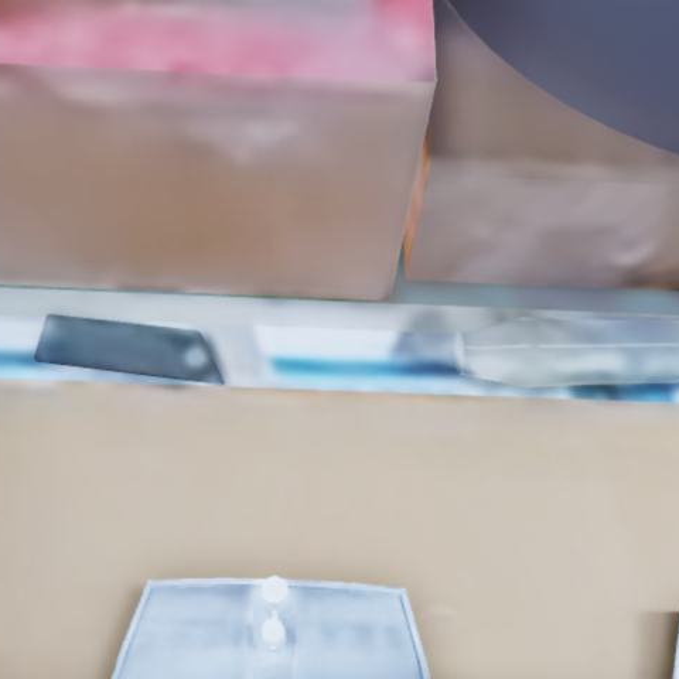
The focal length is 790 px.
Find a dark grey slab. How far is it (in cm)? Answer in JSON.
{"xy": [183, 344], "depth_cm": 23.5}
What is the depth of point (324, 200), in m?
0.207
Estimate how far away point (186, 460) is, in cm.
21.7
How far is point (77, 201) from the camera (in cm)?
21.1
